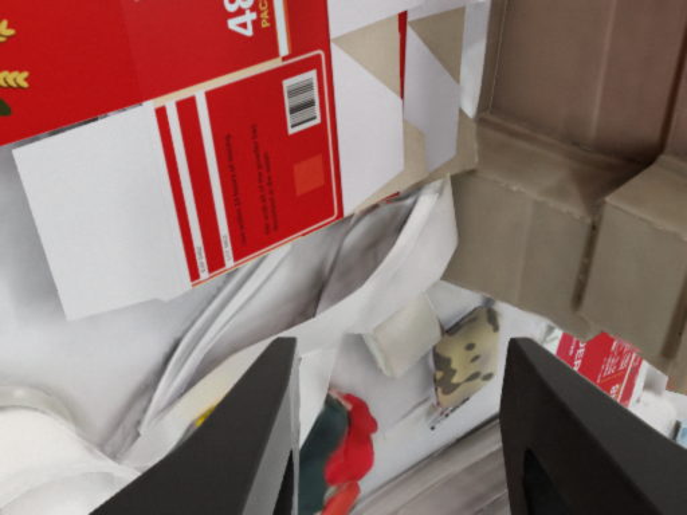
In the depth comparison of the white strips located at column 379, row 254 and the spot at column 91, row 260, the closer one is the spot at column 91, row 260.
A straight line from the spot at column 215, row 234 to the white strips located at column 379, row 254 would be 12 cm long.
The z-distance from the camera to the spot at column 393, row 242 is 45 cm.
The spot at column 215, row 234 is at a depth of 36 cm.
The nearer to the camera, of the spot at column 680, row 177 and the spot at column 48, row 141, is the spot at column 48, row 141.
